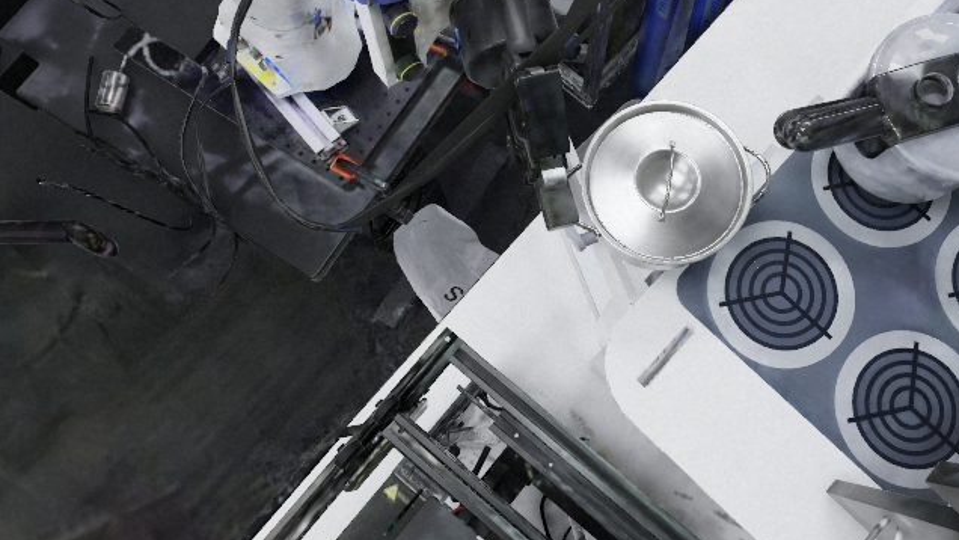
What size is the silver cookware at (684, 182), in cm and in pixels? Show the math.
True size: about 12.0 cm
Edges: (580, 182), (752, 182)
Size in pixels = 752 - 580 = 172 px
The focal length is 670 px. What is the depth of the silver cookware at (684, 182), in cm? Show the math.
Depth = focal length * true size / size in pixels = 670 * 12.0 / 172 = 46.7 cm
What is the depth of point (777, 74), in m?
1.151
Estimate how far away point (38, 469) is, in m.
1.770
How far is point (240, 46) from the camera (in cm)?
95.8
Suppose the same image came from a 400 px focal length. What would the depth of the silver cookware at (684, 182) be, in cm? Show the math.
Depth = focal length * true size / size in pixels = 400 * 12.0 / 172 = 27.9 cm
